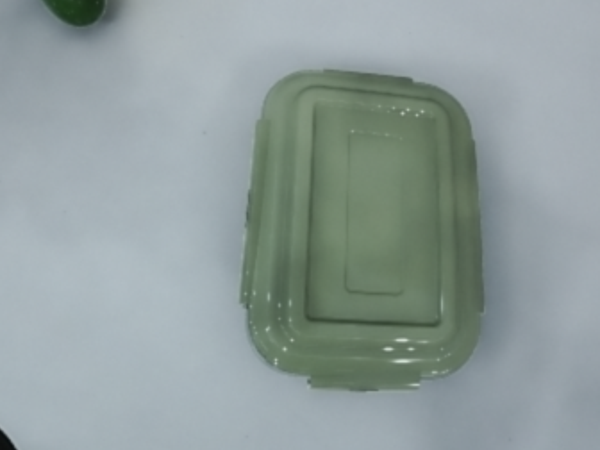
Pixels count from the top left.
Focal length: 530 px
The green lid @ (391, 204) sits 22.9 centimeters from the camera.
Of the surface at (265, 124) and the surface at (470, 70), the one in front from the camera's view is the surface at (265, 124).
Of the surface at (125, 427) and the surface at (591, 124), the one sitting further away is the surface at (591, 124).
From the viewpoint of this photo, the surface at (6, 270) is 25.9 centimeters away.
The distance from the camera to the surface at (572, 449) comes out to 26.3 centimeters.
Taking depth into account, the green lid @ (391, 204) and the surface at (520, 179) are 12.3 centimeters apart.
